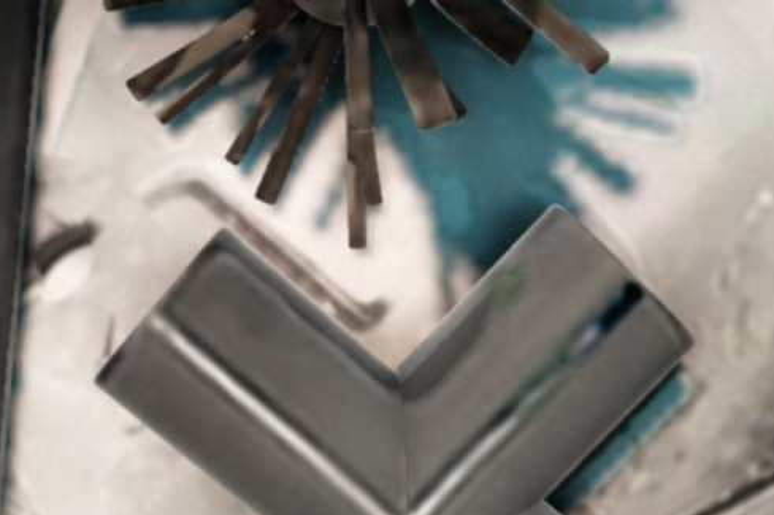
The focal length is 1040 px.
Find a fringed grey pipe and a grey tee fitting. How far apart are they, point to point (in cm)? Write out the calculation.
Fringed grey pipe: at (435, 102), depth: about 10.5 cm
Grey tee fitting: at (486, 434), depth: about 13.4 cm
Difference across the image: about 3.8 cm
Depth difference = 13.4 - 10.5 = 2.9 cm
Distance = sqrt(difference across the image^2 + depth difference^2) = sqrt(3.8^2 + 2.9^2) = 4.8 cm
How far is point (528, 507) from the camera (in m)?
0.141
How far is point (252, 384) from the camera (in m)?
0.130
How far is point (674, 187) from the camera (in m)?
0.158
